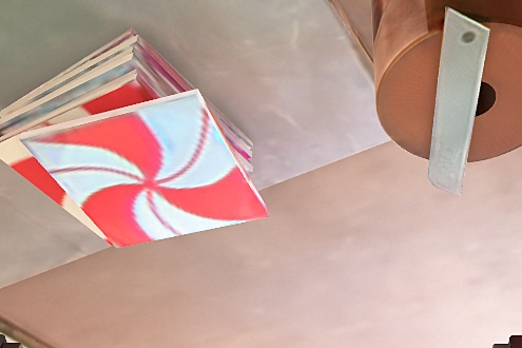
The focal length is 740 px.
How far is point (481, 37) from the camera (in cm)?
28.0
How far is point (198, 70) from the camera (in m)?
0.398
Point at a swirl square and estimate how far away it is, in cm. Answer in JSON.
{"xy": [149, 175], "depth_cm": 40.4}
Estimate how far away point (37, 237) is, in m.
0.512
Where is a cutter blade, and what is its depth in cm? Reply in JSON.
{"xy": [448, 172], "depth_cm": 33.9}
